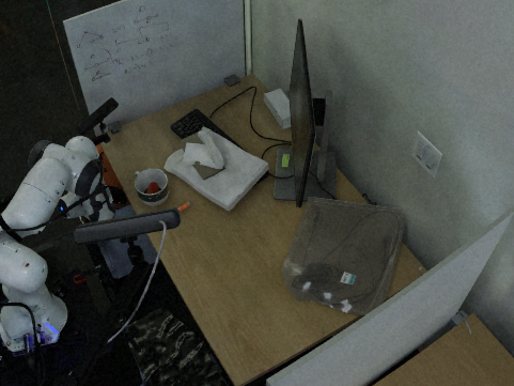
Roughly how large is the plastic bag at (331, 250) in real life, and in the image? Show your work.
Physical size ≈ 35.2 cm
Endpoints: (292, 241), (395, 266)
Size in pixels = sqrt((395 - 292)^2 + (266 - 241)^2) = 106 px
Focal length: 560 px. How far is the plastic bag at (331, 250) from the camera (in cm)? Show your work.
Distance from the camera = focal length * physical size / size in pixels = 560 * 35.2 / 106 = 186.0 cm
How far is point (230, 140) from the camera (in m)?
2.131
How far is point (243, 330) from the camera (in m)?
1.626
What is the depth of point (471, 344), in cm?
156.5
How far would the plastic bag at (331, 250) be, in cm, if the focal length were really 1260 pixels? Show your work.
Distance from the camera = focal length * physical size / size in pixels = 1260 * 35.2 / 106 = 418.4 cm
